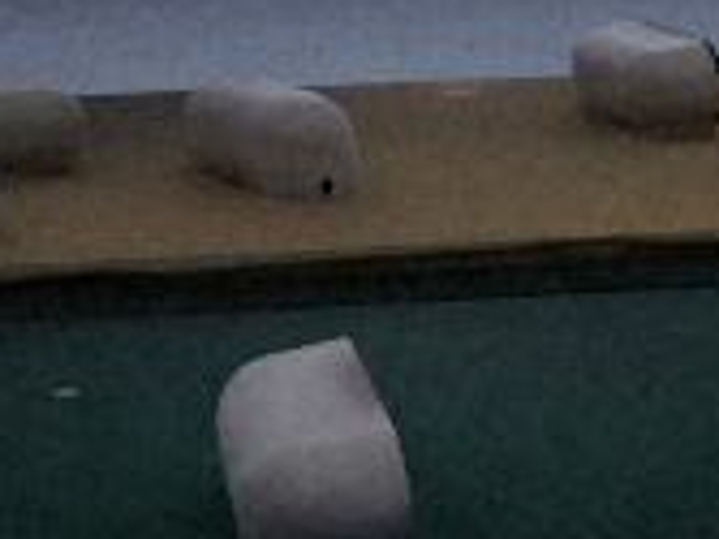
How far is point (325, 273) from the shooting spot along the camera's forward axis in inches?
29.80

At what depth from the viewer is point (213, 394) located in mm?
667

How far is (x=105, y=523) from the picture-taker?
0.562 meters

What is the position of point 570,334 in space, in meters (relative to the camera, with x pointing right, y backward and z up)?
(0.067, -0.710, -0.020)

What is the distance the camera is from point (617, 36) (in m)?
0.977

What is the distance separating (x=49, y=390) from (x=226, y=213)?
156 millimetres

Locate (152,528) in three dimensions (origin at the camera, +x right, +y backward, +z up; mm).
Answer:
(-50, -557, -63)

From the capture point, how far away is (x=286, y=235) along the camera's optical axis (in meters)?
0.780

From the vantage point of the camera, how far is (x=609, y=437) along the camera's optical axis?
0.605 meters

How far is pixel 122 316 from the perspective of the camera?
760mm

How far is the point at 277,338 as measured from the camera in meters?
0.724

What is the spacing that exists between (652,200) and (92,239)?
0.649 feet

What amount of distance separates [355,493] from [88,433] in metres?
0.165

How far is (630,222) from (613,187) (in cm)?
6.0

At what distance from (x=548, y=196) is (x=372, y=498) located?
0.348 metres

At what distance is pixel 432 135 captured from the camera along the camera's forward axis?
0.955m

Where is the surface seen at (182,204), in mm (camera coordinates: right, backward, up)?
(-65, -839, 24)
